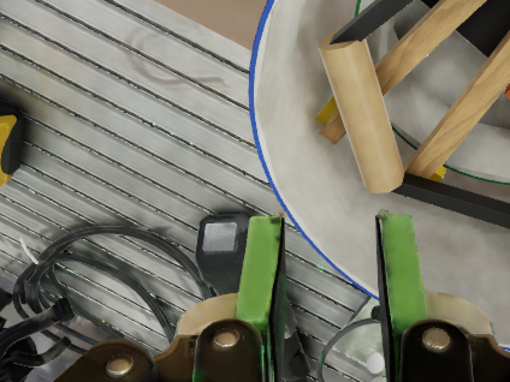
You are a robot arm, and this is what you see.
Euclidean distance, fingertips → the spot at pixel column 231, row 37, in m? About 0.193 metres
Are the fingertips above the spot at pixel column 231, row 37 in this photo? No
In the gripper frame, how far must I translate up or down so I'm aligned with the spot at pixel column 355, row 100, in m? Up by 0.017 metres
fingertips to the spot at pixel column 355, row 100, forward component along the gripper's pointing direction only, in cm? About 5.4 centimetres
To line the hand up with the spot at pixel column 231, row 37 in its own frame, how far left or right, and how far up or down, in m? Left by 0.049 metres and down by 0.011 metres
